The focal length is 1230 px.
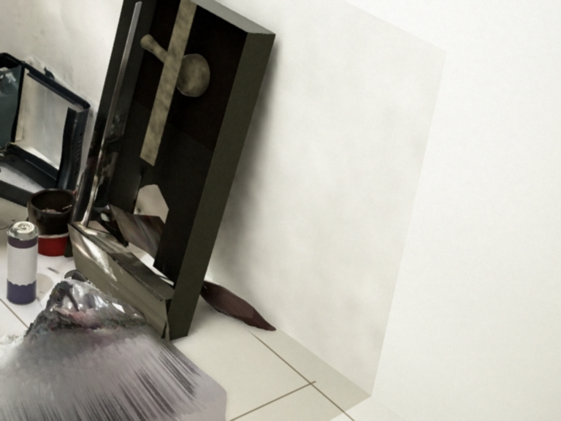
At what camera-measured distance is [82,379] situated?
8.066 ft

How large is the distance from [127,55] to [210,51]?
201 millimetres

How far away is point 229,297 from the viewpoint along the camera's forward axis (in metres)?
2.738

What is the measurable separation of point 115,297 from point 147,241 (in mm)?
142

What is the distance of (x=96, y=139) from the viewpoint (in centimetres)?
275.1

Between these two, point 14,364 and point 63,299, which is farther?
point 63,299

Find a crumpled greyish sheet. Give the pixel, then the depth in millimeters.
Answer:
(121, 305), 2651 millimeters

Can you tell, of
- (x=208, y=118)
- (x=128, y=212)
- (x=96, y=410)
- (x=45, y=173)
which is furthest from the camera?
(x=45, y=173)

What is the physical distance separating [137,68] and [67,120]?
318 mm

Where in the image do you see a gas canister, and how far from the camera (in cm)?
(28, 239), 261.4 cm

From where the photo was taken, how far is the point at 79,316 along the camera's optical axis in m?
2.595

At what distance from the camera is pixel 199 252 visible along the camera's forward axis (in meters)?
2.585

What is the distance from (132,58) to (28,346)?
67.4cm

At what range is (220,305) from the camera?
2.745m

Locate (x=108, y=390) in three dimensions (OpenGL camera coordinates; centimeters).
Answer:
(-34.4, -36.0, -246.1)

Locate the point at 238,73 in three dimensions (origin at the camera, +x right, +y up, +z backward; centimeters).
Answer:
(-8.3, 26.9, -241.8)

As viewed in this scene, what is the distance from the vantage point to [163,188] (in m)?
2.708

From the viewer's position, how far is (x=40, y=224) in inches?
111.03

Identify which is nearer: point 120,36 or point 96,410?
point 96,410
